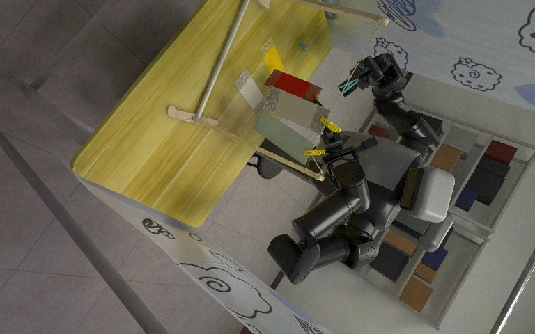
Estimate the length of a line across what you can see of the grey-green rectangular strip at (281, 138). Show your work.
Real size ≈ 6.8 cm
Opposite edges: (277, 146), (289, 127)
Apparent size = √((289 − 277)² + (146 − 127)²) = 22 px
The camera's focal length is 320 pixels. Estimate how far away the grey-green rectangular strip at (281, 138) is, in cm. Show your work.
Depth = focal length × real size ÷ apparent size = 320 × 6.8 ÷ 22 = 98.9 cm
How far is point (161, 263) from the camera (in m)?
2.42
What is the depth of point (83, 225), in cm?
177.7
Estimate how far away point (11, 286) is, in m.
1.62
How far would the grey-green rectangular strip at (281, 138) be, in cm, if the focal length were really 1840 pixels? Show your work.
Depth = focal length × real size ÷ apparent size = 1840 × 6.8 ÷ 22 = 568.7 cm
